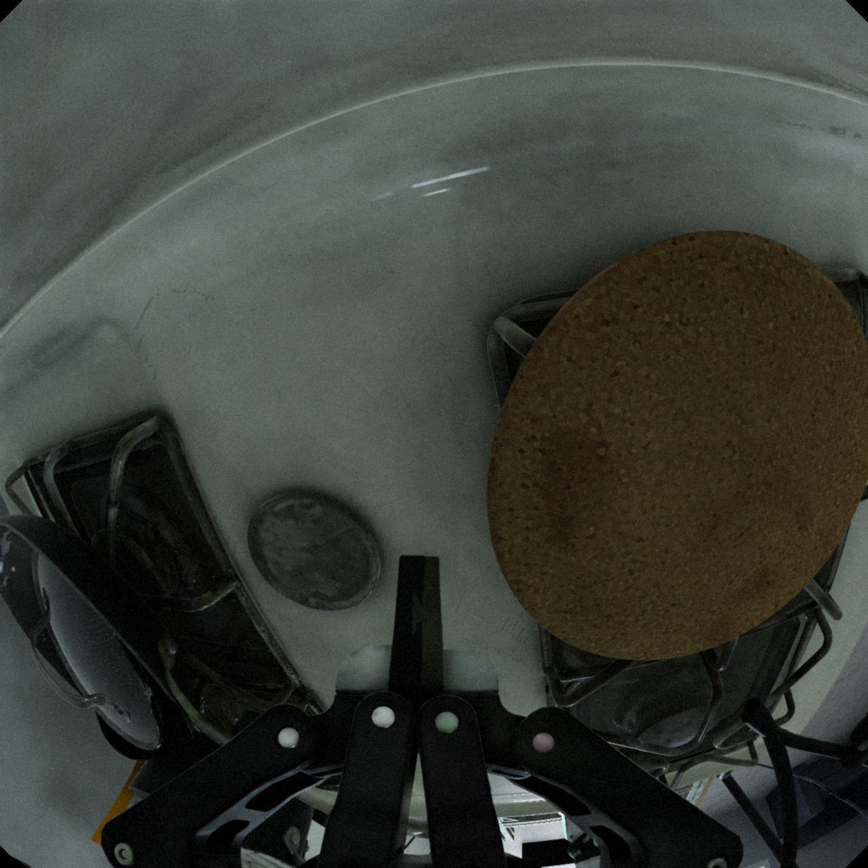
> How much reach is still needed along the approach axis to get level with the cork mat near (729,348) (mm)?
37 mm
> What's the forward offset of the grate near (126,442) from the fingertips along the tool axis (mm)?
67 mm
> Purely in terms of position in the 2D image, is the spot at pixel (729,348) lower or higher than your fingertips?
higher
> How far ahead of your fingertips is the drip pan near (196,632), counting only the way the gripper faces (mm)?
63 mm
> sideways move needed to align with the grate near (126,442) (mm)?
151 mm left
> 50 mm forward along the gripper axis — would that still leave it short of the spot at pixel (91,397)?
yes
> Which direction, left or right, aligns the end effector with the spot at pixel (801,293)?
right
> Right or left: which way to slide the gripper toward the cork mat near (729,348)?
right
